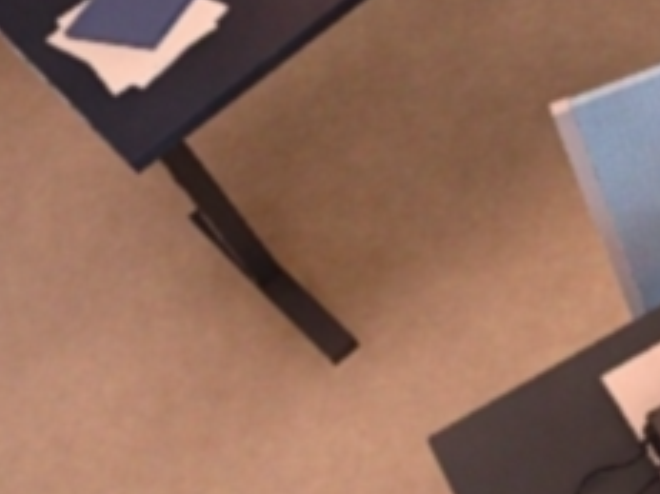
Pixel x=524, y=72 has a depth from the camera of 9.8 ft.
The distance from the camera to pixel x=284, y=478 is 8.2 ft.
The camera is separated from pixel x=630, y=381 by 4.7 ft.
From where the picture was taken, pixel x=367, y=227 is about 9.4 ft away.
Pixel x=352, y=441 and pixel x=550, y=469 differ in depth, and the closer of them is pixel x=550, y=469.
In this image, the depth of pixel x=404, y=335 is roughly 8.6 ft.
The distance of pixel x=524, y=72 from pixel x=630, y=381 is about 5.4 ft.
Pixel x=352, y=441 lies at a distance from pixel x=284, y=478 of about 0.5 ft.
